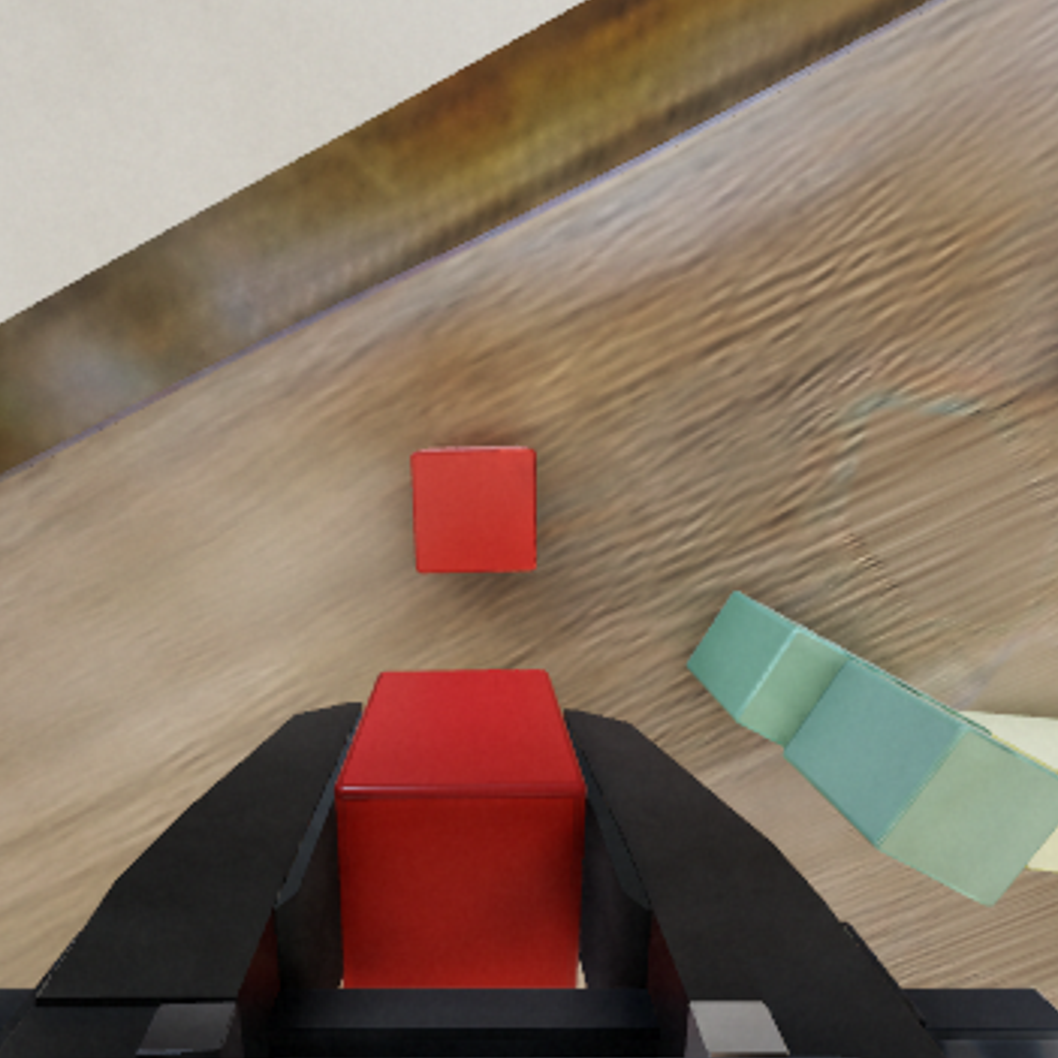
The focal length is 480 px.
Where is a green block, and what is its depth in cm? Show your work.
Position in the image: (926, 770)
Endpoints: (886, 854), (962, 720)
Span in pixels = sqrt((962 - 886)**2 + (854 - 720)**2) = 154 px
Real span ~ 3.0 cm
Distance from the camera = focal length * real span / span in pixels = 480 * 3.0 / 154 = 9.4 cm
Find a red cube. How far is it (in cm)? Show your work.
Position in the image: (510, 791)
Endpoints: (338, 828), (584, 828)
Span in pixels = 584 - 338 = 246 px
Real span ~ 2.8 cm
Distance from the camera = focal length * real span / span in pixels = 480 * 2.8 / 246 = 5.5 cm
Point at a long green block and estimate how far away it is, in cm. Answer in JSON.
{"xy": [773, 667], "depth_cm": 11.9}
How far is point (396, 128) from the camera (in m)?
0.12
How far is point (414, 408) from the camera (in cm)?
13.8
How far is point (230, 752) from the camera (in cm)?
15.5
